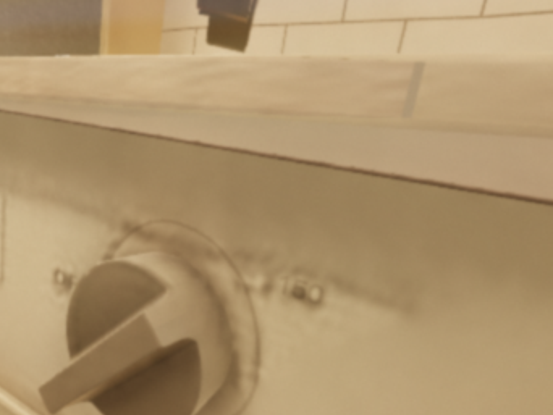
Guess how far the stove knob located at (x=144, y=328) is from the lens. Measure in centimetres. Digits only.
5.4
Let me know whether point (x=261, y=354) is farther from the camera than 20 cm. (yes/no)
no
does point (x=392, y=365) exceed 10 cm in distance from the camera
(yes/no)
no
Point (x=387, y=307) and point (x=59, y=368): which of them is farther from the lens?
point (x=59, y=368)
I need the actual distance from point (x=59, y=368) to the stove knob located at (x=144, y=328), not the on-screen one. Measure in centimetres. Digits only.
6.9
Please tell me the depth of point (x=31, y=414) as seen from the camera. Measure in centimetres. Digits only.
9.9
